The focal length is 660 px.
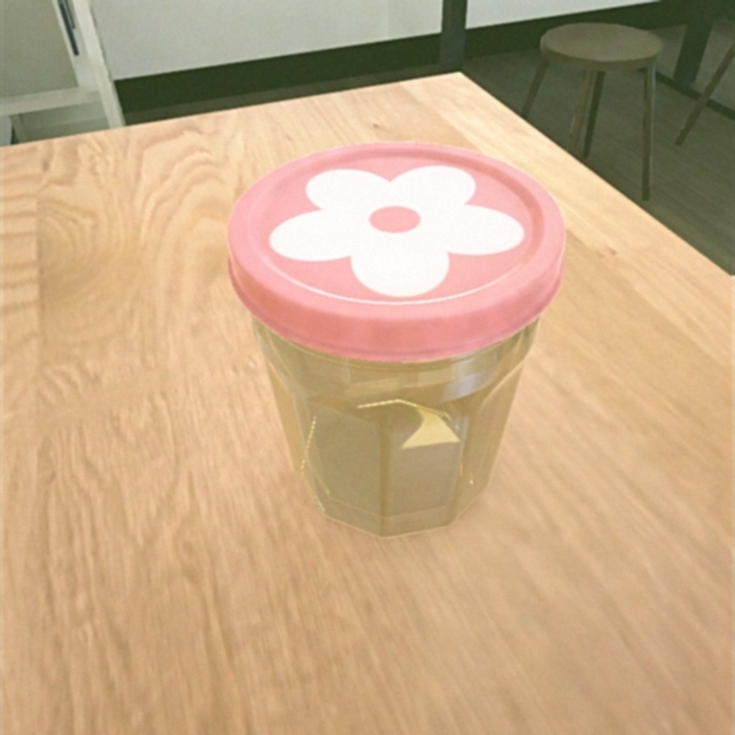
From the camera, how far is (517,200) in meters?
0.171

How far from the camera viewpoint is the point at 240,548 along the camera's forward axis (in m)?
0.207

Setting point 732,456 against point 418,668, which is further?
point 732,456

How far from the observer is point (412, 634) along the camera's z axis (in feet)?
0.609

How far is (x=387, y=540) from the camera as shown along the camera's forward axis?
20.8cm

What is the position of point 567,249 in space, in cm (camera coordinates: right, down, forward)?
(9.8, -5.7, 32.3)

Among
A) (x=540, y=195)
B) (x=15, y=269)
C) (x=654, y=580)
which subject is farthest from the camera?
(x=15, y=269)

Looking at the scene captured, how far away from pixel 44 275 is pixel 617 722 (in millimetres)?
296

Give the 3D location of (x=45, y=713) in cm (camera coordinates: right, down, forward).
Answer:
(-8.4, 9.0, 17.2)

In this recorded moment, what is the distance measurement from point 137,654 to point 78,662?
0.62 inches

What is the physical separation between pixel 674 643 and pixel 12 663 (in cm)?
18.2

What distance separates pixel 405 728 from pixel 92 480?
0.429 ft

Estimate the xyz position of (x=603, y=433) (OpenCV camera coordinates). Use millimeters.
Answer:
(85, 24, 237)

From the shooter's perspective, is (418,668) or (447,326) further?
(418,668)

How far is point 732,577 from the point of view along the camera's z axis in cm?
19.6

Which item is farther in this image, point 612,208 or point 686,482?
point 612,208

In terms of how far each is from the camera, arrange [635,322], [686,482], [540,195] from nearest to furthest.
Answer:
[540,195]
[686,482]
[635,322]

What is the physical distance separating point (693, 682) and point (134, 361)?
22.2cm

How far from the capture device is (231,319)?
28.9cm

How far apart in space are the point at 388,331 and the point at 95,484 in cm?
14.0

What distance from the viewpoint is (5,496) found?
22.3cm

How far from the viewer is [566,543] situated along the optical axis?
0.205m

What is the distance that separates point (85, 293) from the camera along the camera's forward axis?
30.5cm
